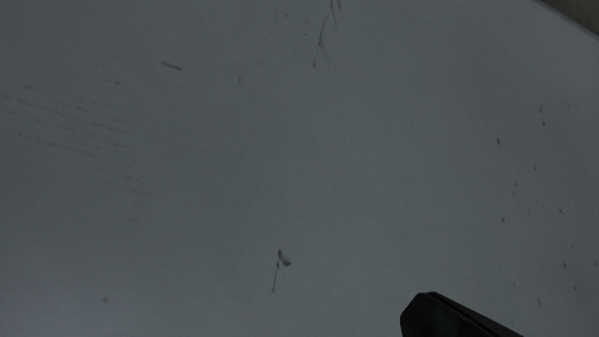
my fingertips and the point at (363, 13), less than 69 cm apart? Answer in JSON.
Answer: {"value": true}
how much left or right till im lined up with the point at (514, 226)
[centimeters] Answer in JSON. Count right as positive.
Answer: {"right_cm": 22.7}
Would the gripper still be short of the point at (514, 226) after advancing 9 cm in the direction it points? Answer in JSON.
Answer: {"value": true}
